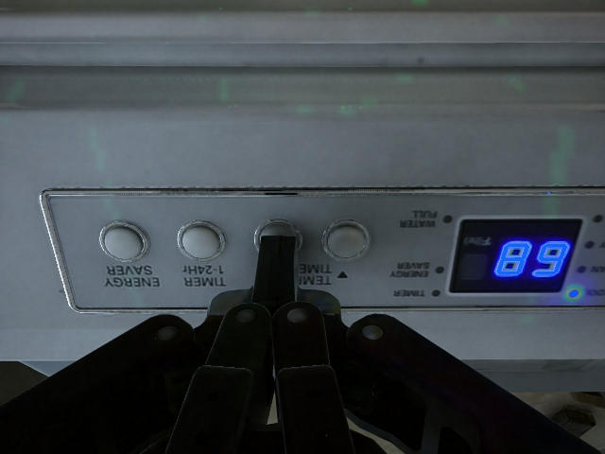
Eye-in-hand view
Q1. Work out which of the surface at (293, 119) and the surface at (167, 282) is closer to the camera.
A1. The surface at (293, 119)

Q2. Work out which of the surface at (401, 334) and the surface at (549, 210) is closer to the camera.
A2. The surface at (401, 334)

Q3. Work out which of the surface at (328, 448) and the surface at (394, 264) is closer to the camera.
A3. The surface at (328, 448)

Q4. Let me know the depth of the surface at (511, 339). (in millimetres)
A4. Around 199mm

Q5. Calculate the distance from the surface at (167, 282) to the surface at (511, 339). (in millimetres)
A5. Around 128mm

